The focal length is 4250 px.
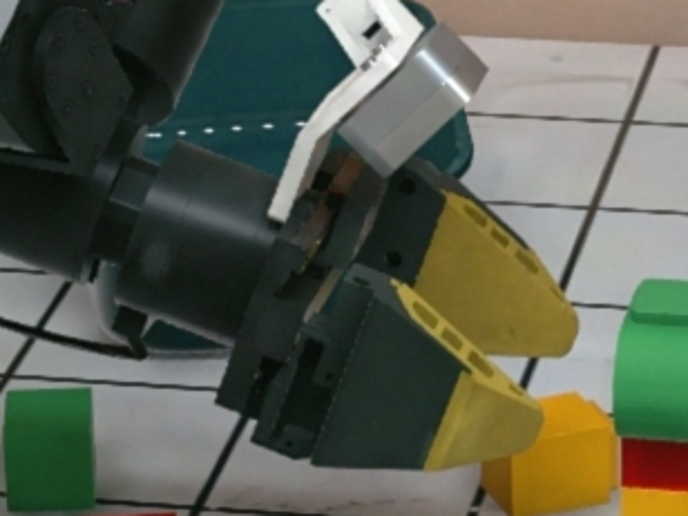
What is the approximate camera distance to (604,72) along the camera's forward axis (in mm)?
1943

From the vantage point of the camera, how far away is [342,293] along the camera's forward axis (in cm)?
131.4

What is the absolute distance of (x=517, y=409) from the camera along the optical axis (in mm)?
1326

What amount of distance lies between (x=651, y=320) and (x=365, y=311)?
0.099 metres

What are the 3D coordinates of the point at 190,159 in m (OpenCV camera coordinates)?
(-0.049, -0.032, 1.373)

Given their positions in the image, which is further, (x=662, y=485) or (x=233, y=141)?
(x=233, y=141)

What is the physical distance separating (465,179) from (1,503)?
35.0 cm

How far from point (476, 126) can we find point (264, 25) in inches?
4.32

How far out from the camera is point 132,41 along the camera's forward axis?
1387 mm

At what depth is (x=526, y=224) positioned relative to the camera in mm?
1782

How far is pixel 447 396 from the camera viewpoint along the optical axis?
1313 mm

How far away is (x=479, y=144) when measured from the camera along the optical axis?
6.123 ft

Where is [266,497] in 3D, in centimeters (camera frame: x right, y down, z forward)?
(-2.8, 8.7, 155.3)

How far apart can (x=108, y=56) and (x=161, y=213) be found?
57mm

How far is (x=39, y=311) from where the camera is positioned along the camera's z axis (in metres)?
1.711
